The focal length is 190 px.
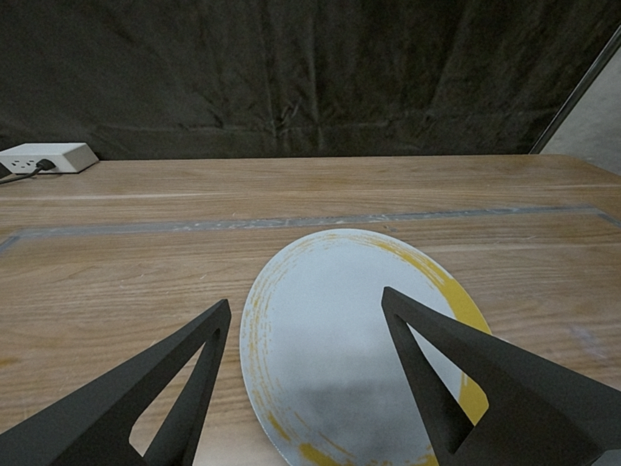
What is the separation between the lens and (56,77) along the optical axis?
378mm

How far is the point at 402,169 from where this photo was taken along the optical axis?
0.483m

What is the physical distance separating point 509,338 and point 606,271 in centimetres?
22.3

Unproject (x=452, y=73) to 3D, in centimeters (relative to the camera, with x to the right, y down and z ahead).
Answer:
(33.3, -37.3, 44.3)

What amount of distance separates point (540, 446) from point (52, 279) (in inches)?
17.50

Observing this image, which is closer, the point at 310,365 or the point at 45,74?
the point at 310,365

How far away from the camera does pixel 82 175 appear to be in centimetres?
44.2

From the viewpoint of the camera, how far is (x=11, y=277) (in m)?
0.252

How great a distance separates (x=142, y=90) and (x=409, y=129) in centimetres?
63.4

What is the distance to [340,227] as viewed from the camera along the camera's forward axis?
32.8cm

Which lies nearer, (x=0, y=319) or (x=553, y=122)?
(x=0, y=319)

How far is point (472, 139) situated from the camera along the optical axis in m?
0.546

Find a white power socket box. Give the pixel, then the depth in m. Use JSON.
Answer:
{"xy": [49, 158], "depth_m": 0.418}

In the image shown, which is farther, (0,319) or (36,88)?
(36,88)

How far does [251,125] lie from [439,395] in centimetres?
53.9

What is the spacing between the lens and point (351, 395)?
0.170 metres

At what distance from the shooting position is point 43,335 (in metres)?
0.203

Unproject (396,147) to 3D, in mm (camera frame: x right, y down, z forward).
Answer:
(245, -243, 537)
